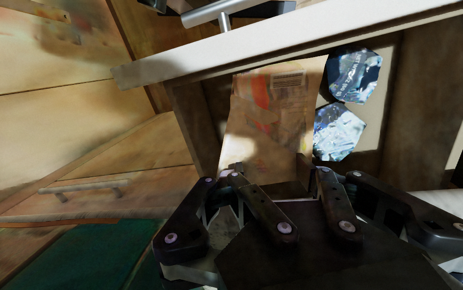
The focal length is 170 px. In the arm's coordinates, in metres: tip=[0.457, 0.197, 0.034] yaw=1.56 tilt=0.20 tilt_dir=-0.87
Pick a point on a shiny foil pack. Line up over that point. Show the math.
Shiny foil pack: pixel (330, 145)
Going straight down, the gripper lands at: (264, 129)
Error right in the image ≈ 0.079 m
Error up in the image ≈ -0.006 m
Image right, in the arm's axes = (cos(yaw), sin(yaw)) = (cos(1.56), sin(1.56)) = (0.011, 1.000)
Image up, in the arm's axes = (-sin(yaw), cos(yaw)) = (-1.000, 0.011)
Move = error right × image right + error up × image up = 0.079 × (0.011, 1.000) + (-0.006) × (-1.000, 0.011) = (0.007, 0.079) m
New position = tip + move = (0.457, 0.197) + (0.007, 0.079) = (0.464, 0.276) m
Length of the move = √(0.007² + 0.079²) = 0.079 m
Already lined up (within 0.02 m)? 0.079 ≥ 0.02, so no
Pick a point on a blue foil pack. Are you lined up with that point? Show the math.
Blue foil pack: pixel (351, 65)
Going straight down, the gripper lands at: (264, 129)
Error right in the image ≈ 0.082 m
Error up in the image ≈ 0.082 m
Image right, in the arm's axes = (cos(yaw), sin(yaw)) = (cos(1.56), sin(1.56)) = (0.011, 1.000)
Image up, in the arm's axes = (-sin(yaw), cos(yaw)) = (-1.000, 0.011)
Move = error right × image right + error up × image up = 0.082 × (0.011, 1.000) + 0.082 × (-1.000, 0.011) = (-0.081, 0.083) m
New position = tip + move = (0.457, 0.197) + (-0.081, 0.083) = (0.376, 0.280) m
Length of the move = √((-0.081)² + 0.083²) = 0.116 m
Lined up (within 0.02 m)? 0.116 ≥ 0.02, so no
